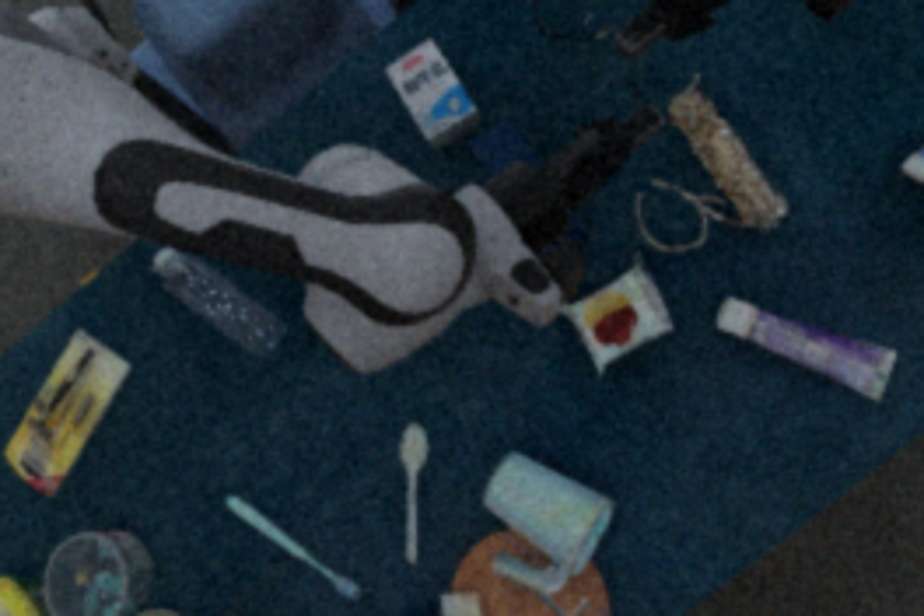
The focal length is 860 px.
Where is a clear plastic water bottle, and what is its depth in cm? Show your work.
Position in the image: (264, 334)
Endpoints: (168, 263), (276, 344)
Size in pixels = sqrt((276 - 168)^2 + (344 - 263)^2) = 135 px
Actual size ≈ 16.0 cm
Depth = focal length * actual size / size in pixels = 860 * 16.0 / 135 = 101.9 cm
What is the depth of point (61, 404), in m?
1.064
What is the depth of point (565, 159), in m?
0.710
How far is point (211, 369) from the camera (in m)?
1.019
